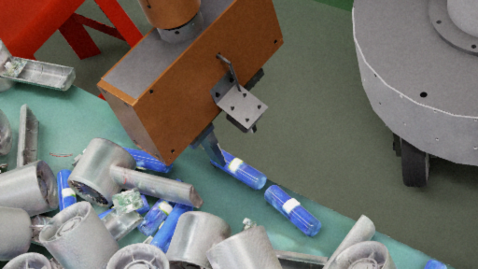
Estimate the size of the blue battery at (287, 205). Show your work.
True size ≈ 6.4 cm
Edges: (268, 188), (318, 232)
Apparent size = √((318 - 268)² + (232 - 188)²) = 67 px
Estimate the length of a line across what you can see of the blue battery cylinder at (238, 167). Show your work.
True size ≈ 1.8 cm
Edges: (234, 177), (243, 160)
Apparent size = √((243 - 234)² + (177 - 160)²) = 19 px
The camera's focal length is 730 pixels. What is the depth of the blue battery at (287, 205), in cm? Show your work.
Distance = focal length · true size / apparent size = 730 · 6.4 / 67 = 69.7 cm
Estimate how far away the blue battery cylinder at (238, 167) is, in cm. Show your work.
Distance = focal length · true size / apparent size = 730 · 1.8 / 19 = 69.2 cm
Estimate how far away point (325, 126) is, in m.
1.686
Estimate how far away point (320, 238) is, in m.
0.671
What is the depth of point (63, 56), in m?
2.062
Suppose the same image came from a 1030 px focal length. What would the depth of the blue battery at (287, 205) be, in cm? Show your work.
Distance = focal length · true size / apparent size = 1030 · 6.4 / 67 = 98.4 cm
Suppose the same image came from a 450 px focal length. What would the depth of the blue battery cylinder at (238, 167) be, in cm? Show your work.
Distance = focal length · true size / apparent size = 450 · 1.8 / 19 = 42.6 cm
